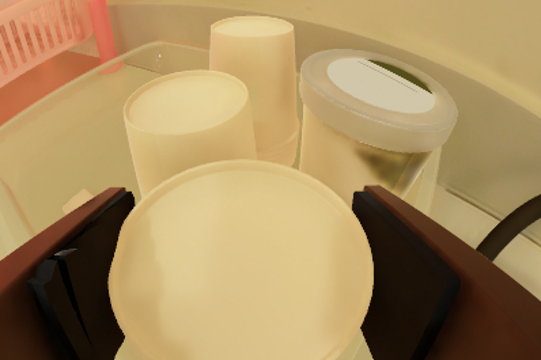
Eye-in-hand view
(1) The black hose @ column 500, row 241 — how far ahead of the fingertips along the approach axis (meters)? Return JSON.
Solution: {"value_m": 0.042}
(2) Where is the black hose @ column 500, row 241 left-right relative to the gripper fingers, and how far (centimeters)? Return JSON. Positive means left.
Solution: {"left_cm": -14.6}
